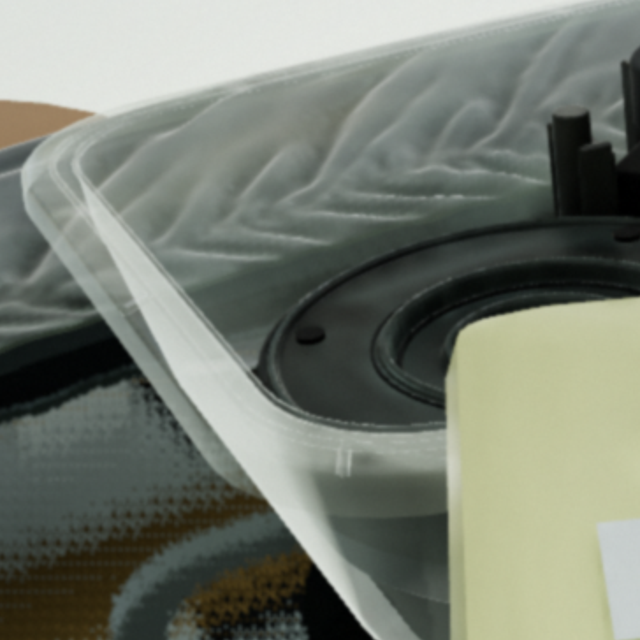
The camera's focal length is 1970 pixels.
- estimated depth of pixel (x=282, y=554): 25.3 centimeters.
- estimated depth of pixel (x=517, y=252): 27.1 centimeters.
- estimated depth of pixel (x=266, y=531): 25.9 centimeters.
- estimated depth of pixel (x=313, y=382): 24.2 centimeters.
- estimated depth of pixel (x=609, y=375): 15.8 centimeters.
